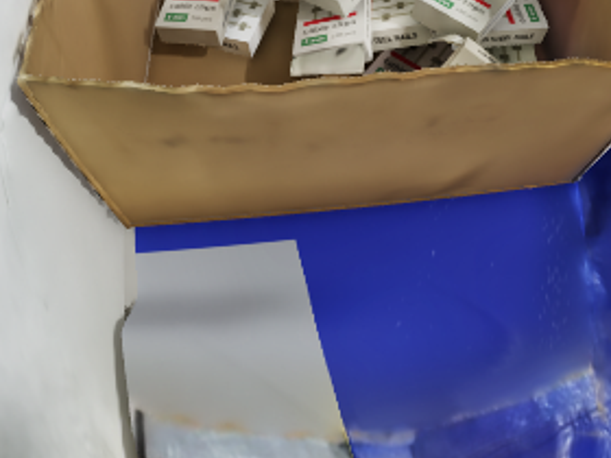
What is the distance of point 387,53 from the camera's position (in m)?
0.449

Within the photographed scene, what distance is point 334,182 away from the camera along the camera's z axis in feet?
1.263

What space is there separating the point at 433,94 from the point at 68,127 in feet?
0.710

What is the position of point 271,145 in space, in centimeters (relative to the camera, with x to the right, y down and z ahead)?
(-2.1, -4.9, 31.1)

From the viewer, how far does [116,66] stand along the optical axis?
407mm

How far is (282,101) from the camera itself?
250 millimetres

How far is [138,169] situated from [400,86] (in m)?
0.195

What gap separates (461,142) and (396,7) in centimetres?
18.0

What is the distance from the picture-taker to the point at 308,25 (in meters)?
0.426

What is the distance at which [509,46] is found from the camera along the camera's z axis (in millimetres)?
444

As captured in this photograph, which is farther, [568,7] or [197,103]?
[568,7]

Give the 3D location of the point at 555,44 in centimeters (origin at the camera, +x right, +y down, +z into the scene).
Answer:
(22.5, -16.6, 41.8)

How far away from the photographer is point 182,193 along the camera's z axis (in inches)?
15.38

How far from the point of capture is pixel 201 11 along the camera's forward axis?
0.447 metres

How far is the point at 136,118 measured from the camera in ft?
0.920

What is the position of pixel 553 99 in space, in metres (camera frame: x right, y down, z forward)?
(0.144, -0.074, 0.277)

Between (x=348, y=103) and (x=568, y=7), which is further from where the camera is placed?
(x=568, y=7)

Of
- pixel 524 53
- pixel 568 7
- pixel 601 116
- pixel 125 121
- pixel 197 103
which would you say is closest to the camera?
pixel 197 103

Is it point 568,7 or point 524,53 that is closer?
point 568,7

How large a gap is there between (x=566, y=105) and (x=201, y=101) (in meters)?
0.214

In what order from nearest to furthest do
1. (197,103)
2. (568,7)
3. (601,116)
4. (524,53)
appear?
(197,103) < (601,116) < (568,7) < (524,53)

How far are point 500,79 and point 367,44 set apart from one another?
0.588 ft
